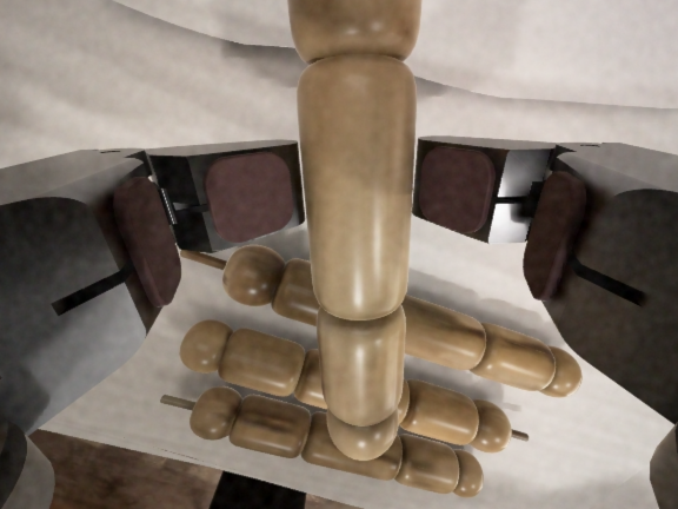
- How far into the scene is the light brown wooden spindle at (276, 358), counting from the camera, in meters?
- 0.252 meters.
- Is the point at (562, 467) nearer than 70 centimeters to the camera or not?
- Yes.
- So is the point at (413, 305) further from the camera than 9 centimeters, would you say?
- Yes.
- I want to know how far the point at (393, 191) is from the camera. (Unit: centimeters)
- 10.9 centimeters.
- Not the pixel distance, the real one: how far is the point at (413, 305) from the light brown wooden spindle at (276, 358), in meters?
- 0.125 meters.
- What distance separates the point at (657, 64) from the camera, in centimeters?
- 16.9 centimeters.
